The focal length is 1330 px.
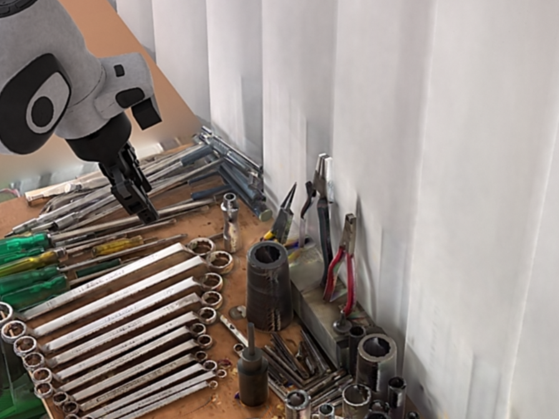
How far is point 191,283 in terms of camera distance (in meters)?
1.74

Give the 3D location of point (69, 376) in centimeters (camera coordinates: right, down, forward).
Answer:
(-26.1, 20.7, 165.6)

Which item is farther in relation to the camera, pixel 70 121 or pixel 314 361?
pixel 314 361

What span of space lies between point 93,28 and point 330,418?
975 mm

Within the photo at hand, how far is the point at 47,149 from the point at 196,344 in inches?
18.68

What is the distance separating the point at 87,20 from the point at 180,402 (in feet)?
2.80

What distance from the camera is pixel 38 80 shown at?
1380 millimetres

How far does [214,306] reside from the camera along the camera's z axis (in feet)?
5.69

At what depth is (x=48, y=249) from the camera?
1.81 m

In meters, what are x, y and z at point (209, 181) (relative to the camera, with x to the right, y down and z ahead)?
(-0.101, -0.040, 1.920)

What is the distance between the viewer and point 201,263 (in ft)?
5.80

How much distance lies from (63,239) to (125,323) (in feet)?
0.58

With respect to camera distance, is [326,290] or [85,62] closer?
[85,62]

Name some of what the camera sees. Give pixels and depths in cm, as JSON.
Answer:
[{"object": "waisted chrome socket", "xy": [234, 230], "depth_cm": 179.6}, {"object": "ring wrench", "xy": [102, 322], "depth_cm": 171.3}, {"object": "green screwdriver", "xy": [24, 279], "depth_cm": 174.8}]

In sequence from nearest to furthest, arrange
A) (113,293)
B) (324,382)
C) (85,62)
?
1. (85,62)
2. (324,382)
3. (113,293)

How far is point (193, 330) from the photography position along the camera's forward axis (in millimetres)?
1715

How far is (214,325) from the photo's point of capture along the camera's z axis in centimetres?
172.2

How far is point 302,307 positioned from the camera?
1.70 meters
